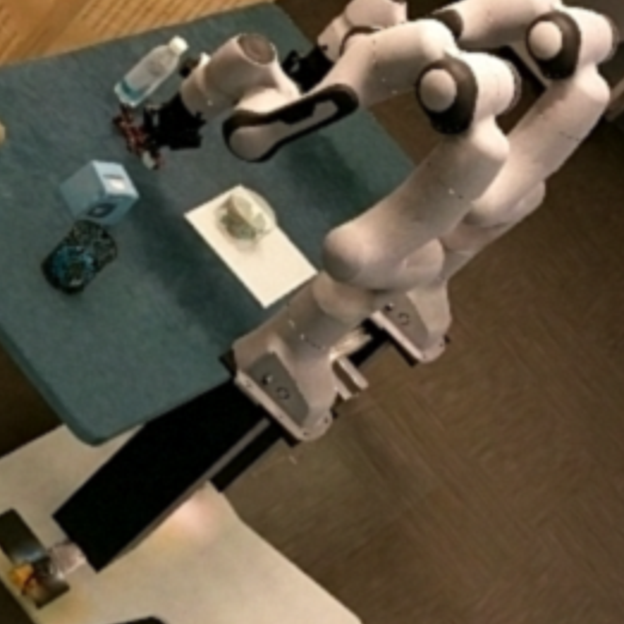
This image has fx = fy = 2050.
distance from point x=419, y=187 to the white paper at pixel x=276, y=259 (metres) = 0.61
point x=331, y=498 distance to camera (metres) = 4.86
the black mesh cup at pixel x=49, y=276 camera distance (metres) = 3.40
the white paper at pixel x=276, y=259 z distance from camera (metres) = 3.90
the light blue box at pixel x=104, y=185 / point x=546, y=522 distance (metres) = 2.26
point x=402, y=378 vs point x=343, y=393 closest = point x=343, y=393
